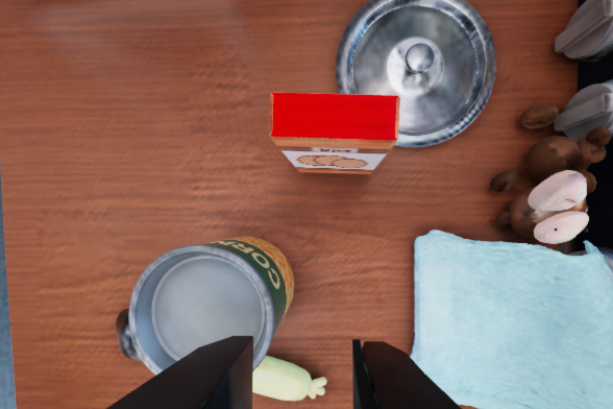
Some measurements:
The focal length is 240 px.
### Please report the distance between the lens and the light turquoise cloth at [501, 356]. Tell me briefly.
I'd estimate 14.6 centimetres.

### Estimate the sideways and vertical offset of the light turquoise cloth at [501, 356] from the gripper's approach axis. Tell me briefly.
Move the gripper 11.3 centimetres right and 4.0 centimetres down.

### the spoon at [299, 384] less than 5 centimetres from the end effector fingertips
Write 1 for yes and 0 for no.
0

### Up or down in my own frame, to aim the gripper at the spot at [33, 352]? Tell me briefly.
Move down.

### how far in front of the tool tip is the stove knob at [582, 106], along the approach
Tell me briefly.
Roughly 7.2 centimetres ahead of the tips.

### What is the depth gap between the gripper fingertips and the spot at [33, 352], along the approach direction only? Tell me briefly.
10.2 centimetres along the approach axis.

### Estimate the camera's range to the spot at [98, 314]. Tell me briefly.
The spot at [98, 314] sits about 16.6 centimetres away.

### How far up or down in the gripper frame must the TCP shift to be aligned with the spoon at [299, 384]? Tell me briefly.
Move 6.0 centimetres down.

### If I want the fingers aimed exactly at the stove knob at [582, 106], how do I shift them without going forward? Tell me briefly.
You'd go 14.9 centimetres right and 10.7 centimetres up.

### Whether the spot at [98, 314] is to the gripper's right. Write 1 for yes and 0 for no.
0

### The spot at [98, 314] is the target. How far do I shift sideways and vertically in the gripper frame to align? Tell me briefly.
The gripper should go 15.4 centimetres left and 2.3 centimetres down.

